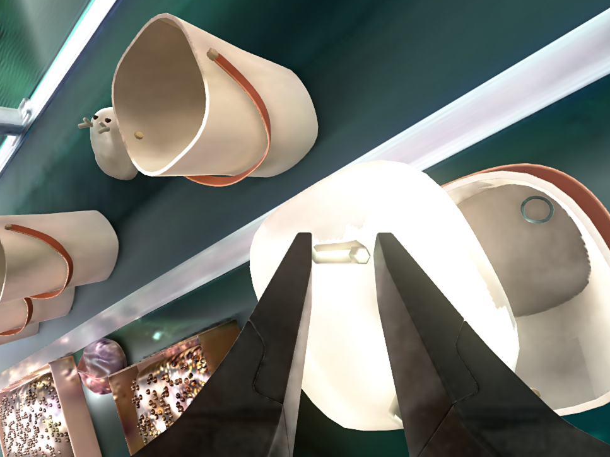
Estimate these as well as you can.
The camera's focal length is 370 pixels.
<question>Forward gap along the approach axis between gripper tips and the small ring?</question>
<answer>~117 millimetres.</answer>
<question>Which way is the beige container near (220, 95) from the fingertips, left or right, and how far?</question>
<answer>70 millimetres to the left.</answer>
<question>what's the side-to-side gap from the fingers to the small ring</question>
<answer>157 millimetres to the right.</answer>
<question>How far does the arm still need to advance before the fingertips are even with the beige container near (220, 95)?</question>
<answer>~166 millimetres.</answer>
